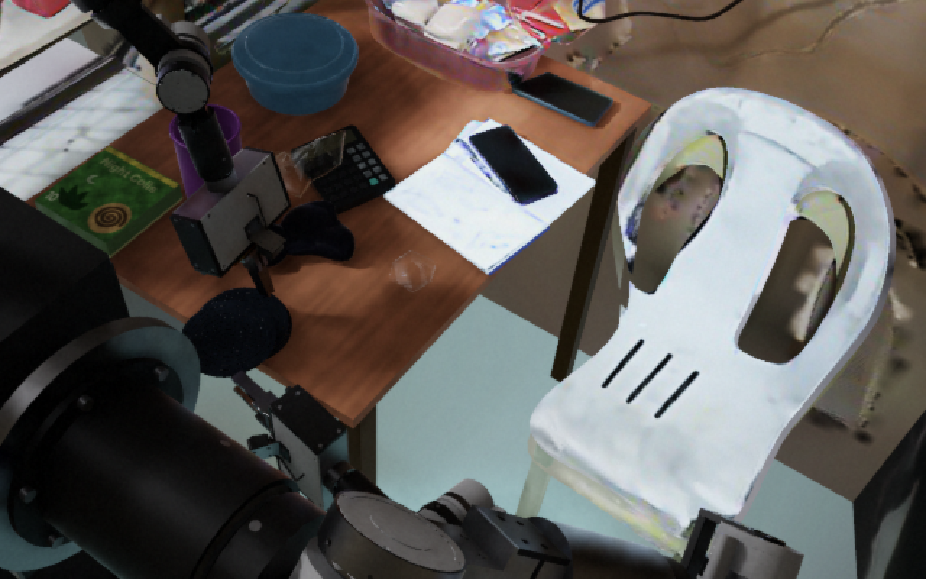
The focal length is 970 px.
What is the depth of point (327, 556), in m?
0.60
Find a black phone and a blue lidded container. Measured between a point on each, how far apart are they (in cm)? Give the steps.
Black phone: at (569, 103), depth ≈ 157.4 cm
Blue lidded container: at (310, 71), depth ≈ 146.4 cm
Offset across the image ≈ 40.3 cm
Depth offset = 157.4 - 146.4 = 11.0 cm
Straight-line distance = sqrt(offset across the image^2 + depth offset^2) = sqrt(40.3^2 + 11.0^2) = 41.8 cm
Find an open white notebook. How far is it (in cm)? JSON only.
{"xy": [449, 188], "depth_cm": 143.0}
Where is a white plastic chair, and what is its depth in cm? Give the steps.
Pixel: (722, 423)
Edge pixels: (592, 476), (823, 120)
Size in pixels = sqrt((823 - 592)^2 + (476 - 120)^2) = 424 px
Physical size ≈ 63.5 cm
Depth = focal length * physical size / size in pixels = 970 * 63.5 / 424 = 145.3 cm
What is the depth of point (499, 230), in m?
1.38
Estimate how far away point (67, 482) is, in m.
0.65
